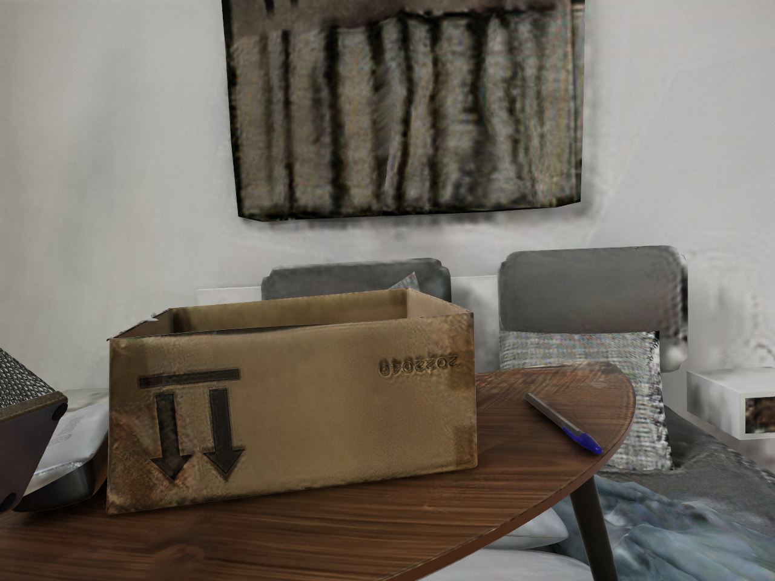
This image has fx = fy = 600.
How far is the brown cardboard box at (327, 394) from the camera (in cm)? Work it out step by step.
Physical size ≈ 23.1 cm
Endpoints: (109, 414), (475, 382)
Apparent size = √((475 − 109)² + (414 − 382)²) = 367 px
Depth = focal length × physical size ÷ apparent size = 600 × 23.1 ÷ 367 = 37.8 cm
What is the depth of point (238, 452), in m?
0.382
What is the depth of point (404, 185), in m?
2.142
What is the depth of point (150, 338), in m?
0.369
